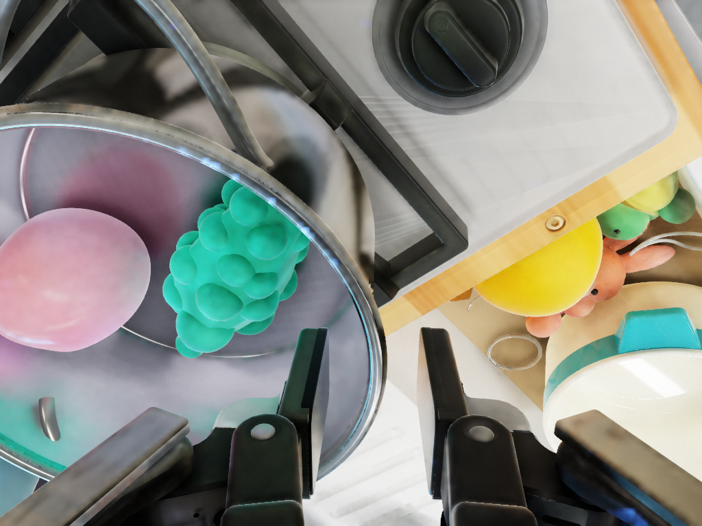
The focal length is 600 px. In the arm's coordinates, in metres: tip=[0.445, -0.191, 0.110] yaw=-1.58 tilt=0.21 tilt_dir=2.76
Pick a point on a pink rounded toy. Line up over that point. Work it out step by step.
Pink rounded toy: pixel (42, 266)
Going straight down, the gripper lands at: (382, 214)
Gap right in the picture ≈ -0.088 m
Gap up in the picture ≈ 0.017 m, after correcting for the viewing angle (in raw pixels, the point is below the landing spot)
Picture right, in the arm's axes = (cos(yaw), sin(yaw)) = (cos(-1.58), sin(-1.58)) = (-0.009, -1.000)
Picture up, in the arm's axes = (-sin(yaw), cos(yaw)) = (1.000, -0.009)
Move = gap right × picture right + gap up × picture up = -0.088 × (-0.009, -1.000) + 0.017 × (1.000, -0.009) = (0.018, 0.088) m
Target = tip + move = (0.445, -0.191) + (0.018, 0.088) = (0.463, -0.103) m
Length of the move = √(0.018² + 0.088²) = 0.090 m
Lined up before the move (within 0.02 m)? 0.090 ≥ 0.02, so no
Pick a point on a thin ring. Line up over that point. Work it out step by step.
Thin ring: pixel (511, 335)
Going straight down, the gripper lands at: (382, 214)
Gap right in the picture ≈ 0.082 m
Gap up in the picture ≈ -0.149 m
Picture right, in the arm's axes = (cos(yaw), sin(yaw)) = (cos(-1.58), sin(-1.58)) = (-0.009, -1.000)
Picture up, in the arm's axes = (-sin(yaw), cos(yaw)) = (1.000, -0.009)
Move = gap right × picture right + gap up × picture up = 0.082 × (-0.009, -1.000) + (-0.149) × (1.000, -0.009) = (-0.150, -0.081) m
Target = tip + move = (0.445, -0.191) + (-0.150, -0.081) = (0.295, -0.272) m
Length of the move = √((-0.150)² + (-0.081)²) = 0.170 m
Lined up before the move (within 0.02 m)? 0.170 ≥ 0.02, so no
